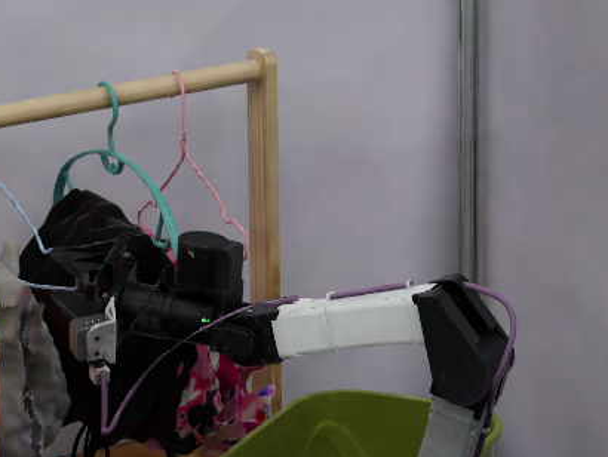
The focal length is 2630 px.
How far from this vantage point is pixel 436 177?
363.5cm

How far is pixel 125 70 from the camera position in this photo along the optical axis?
347.5cm

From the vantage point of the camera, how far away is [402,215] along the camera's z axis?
3.638 m

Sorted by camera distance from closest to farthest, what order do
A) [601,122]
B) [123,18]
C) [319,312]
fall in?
[319,312] < [601,122] < [123,18]

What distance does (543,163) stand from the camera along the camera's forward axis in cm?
338.0

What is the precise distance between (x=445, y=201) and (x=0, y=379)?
79.7 cm

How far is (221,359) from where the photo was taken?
3.280 meters

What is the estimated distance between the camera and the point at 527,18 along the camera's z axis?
3.388 meters

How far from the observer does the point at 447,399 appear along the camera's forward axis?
279.0cm

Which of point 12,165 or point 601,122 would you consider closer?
point 601,122

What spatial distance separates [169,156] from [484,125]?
0.434 metres

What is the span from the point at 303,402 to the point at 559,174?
1.419 ft

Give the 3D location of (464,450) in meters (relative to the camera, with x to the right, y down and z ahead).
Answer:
(0.172, 0.237, 2.823)

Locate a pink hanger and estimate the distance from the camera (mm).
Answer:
(184, 155), 3285 mm

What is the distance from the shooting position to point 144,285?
9.628 ft

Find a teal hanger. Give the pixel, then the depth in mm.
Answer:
(168, 214), 3101 mm

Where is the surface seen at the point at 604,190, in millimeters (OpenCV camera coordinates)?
(361, -46, 3177)

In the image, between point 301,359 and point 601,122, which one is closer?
point 601,122

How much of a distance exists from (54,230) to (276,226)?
30.0 centimetres
